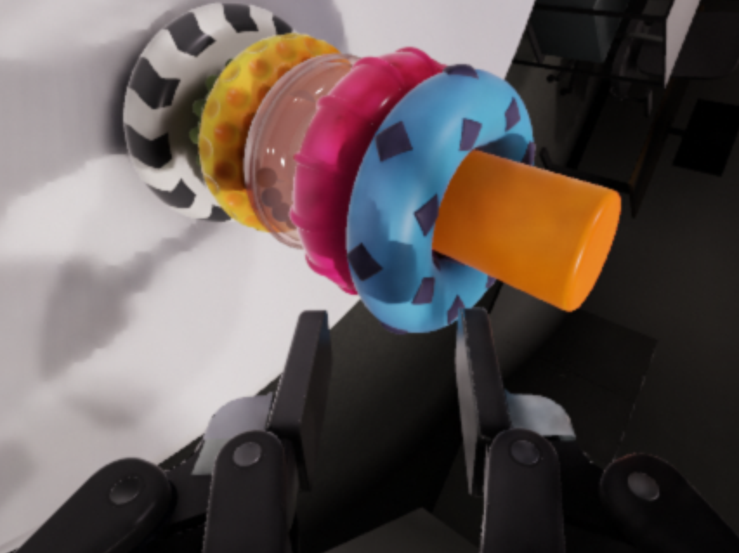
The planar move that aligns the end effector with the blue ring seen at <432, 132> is 0.011 m to the right and 0.044 m up.
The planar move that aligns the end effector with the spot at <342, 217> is 0.017 m to the left and 0.014 m up.
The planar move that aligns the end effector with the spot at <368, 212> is 0.008 m to the left and 0.024 m up.
